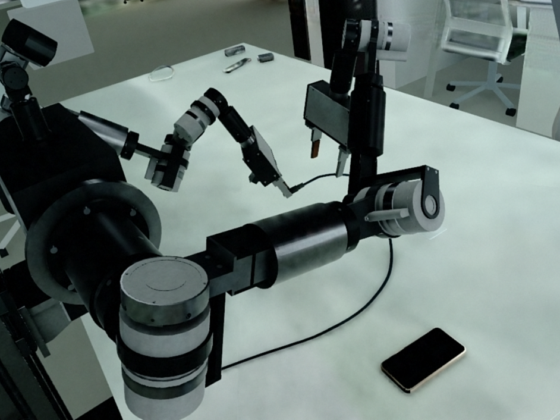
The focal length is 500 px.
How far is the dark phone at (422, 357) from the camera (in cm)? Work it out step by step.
Actual size ≈ 7.5 cm
Opposite edges: (411, 342), (435, 375)
Size in the image = √((435 - 411)² + (375 - 342)²) = 41 px
Distance from the camera = focal length × actual size / size in the image = 500 × 7.5 / 41 = 91.5 cm
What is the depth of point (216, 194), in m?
1.55
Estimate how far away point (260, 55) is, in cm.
261.0
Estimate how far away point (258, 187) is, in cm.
154.8
